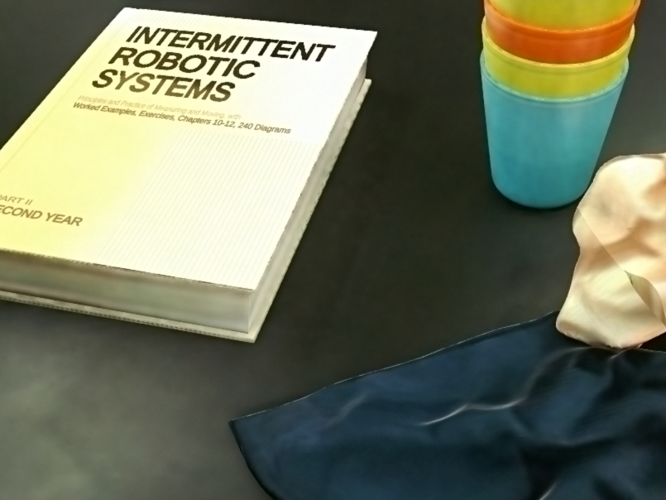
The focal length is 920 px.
The camera is separated from the orange cup located at (559, 46) by 0.447m.
Relative to the camera, the blue cup located at (529, 170) sits at a depth of 0.508m.
From the lens, the surface at (528, 408) is about 0.399m away.
By my estimate, the surface at (263, 202) is 0.495m from the camera.
Seen from the camera, the surface at (566, 153) lies at a depth of 0.495m.
From the viewpoint of this photo, the surface at (216, 249) is 0.470m away.
Between the surface at (522, 444) and the surface at (435, 146), the greater distance from the camera belongs to the surface at (435, 146).
